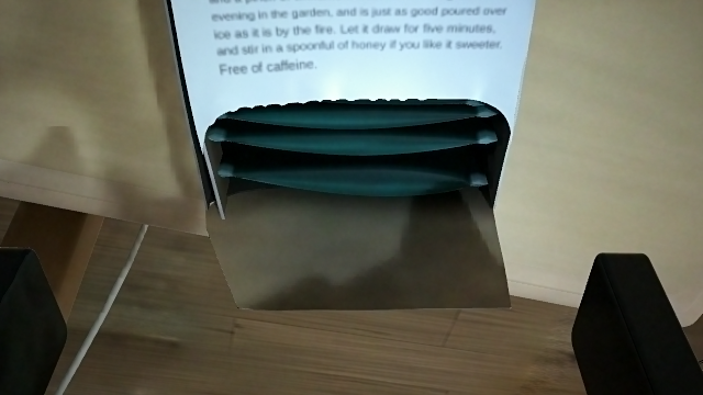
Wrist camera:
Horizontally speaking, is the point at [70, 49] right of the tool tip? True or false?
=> False.
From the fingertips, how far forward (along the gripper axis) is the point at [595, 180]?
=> Approximately 4.7 in.
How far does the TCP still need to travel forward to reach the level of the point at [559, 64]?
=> Approximately 4.7 in.
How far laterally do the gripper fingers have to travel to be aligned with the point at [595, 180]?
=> 4.0 in right.
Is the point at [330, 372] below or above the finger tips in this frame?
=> Below.
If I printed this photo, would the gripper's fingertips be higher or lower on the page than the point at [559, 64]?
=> Lower.
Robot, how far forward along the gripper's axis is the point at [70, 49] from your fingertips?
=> Approximately 4.8 in.
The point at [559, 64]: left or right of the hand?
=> Right.
